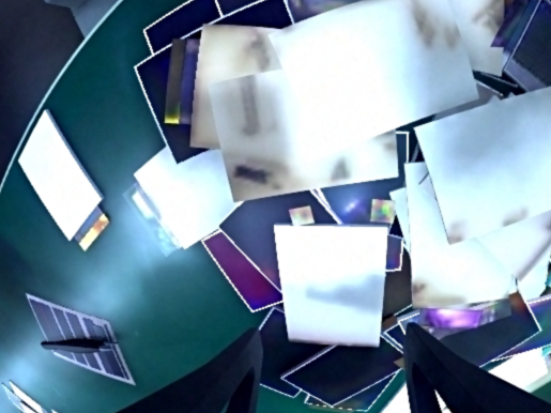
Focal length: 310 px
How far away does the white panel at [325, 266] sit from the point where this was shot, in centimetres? Close to 12.6 cm.
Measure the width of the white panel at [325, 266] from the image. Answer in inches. Approximately 1.7 in.
